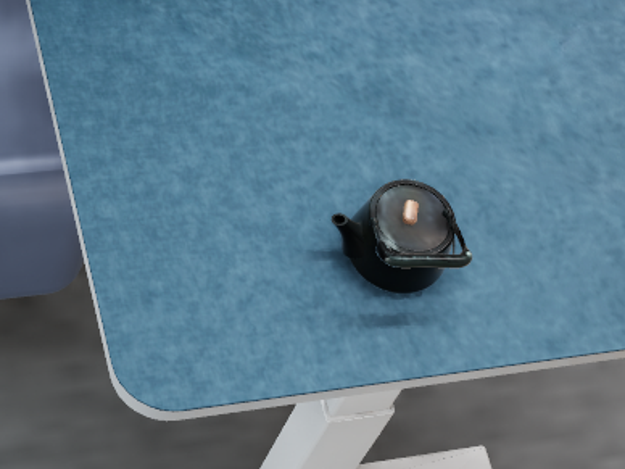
what depth is the black kettle at pixel (x=389, y=263) at
[metres]
Answer:
The depth is 1.52 m.
how far away is the spot at pixel (x=356, y=2) from the camera in this shot
[metres]
Answer:
The depth is 1.75 m.
How far from the camera would you say the spot at pixel (x=73, y=187) is in metres?
Answer:
The depth is 1.57 m.
